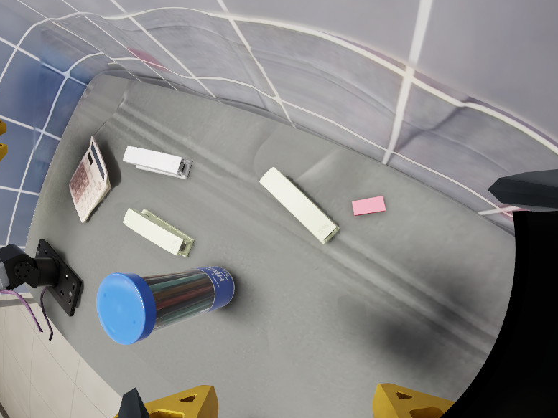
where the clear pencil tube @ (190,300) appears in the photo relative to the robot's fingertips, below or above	above
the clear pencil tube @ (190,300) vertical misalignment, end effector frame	3.5 inches down
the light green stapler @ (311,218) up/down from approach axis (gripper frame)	1.1 inches down
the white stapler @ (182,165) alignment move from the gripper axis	6.8 inches left and 1.2 inches up
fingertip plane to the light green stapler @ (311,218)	10.9 inches
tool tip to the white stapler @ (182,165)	16.3 inches
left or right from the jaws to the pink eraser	right
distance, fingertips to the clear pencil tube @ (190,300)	9.1 inches
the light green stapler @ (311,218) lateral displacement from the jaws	1.0 inches right
